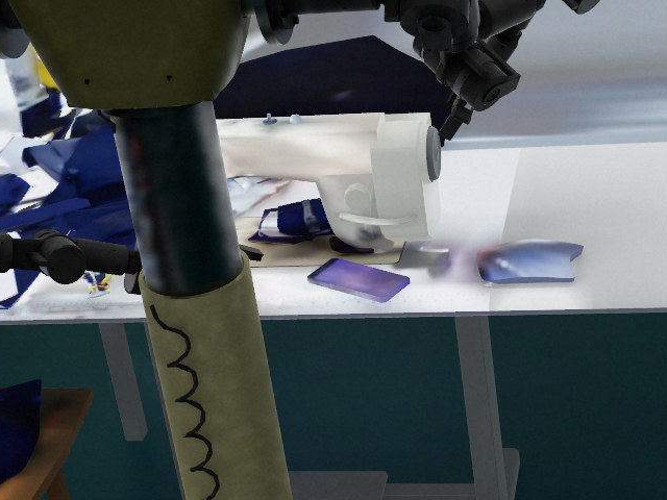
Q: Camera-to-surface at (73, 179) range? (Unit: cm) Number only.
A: 327
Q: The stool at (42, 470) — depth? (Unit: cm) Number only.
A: 287
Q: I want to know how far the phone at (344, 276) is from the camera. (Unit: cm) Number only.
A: 286
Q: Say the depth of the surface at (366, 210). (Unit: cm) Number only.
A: 290
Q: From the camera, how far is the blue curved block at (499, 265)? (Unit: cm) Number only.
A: 281
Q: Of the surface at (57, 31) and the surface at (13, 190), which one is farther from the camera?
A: surface at (13, 190)
